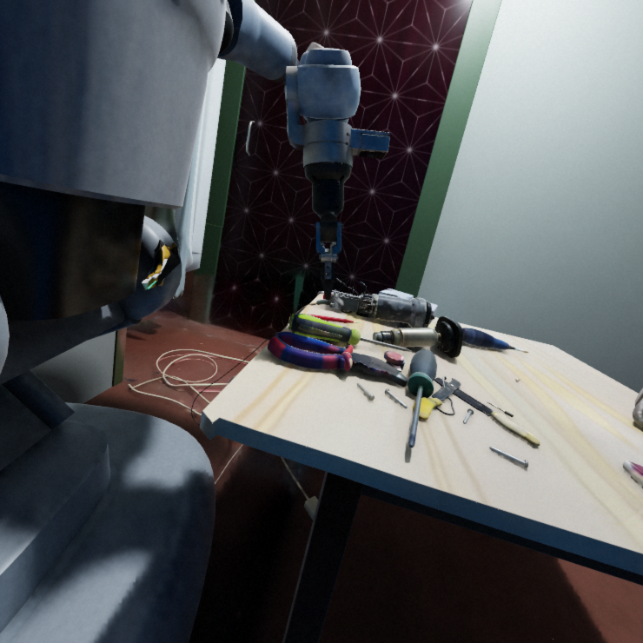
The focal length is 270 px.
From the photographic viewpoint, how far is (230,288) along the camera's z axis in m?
1.531

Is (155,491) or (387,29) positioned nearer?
(155,491)

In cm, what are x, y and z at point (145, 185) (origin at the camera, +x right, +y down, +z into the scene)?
(-13.4, -10.9, 18.9)

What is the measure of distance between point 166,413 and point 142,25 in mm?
1004

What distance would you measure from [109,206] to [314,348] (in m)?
0.282

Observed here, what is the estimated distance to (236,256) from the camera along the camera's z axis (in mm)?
1463

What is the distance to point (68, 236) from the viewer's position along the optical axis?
183mm

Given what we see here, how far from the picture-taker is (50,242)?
177 mm

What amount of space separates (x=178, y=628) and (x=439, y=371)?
17.42 inches

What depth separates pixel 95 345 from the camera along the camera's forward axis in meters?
0.861

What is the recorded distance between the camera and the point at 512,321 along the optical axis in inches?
54.36

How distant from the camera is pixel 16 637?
0.301 m

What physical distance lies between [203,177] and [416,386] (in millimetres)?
1331

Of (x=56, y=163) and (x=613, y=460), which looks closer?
(x=56, y=163)

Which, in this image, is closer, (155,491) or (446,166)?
(155,491)

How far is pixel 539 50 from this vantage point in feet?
3.196

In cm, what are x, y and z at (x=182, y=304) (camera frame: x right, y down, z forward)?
(-94.2, -17.1, 181.1)
